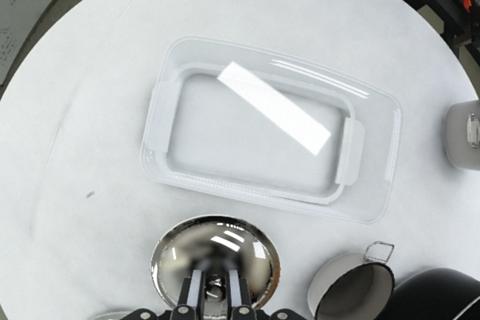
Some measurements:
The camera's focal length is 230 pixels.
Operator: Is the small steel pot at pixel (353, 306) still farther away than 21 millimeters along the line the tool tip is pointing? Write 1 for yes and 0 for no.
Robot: 1
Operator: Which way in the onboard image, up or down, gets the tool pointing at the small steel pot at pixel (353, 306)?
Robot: down
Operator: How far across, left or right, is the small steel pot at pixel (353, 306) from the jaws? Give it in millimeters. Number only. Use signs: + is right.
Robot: 155
